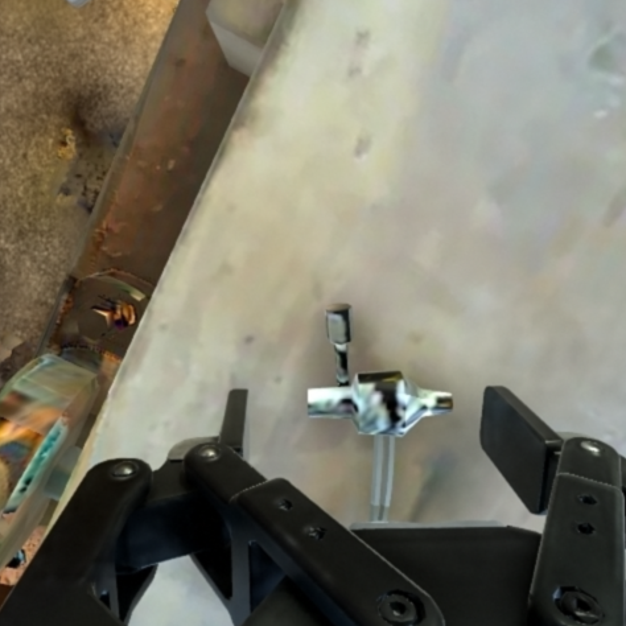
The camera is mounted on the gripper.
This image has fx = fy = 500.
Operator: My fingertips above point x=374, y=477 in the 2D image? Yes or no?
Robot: yes
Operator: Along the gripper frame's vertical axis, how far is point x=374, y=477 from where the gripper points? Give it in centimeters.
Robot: 3.9 down
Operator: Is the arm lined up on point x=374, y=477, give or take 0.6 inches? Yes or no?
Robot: no
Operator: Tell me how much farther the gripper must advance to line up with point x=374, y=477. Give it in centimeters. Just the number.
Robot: 1.4
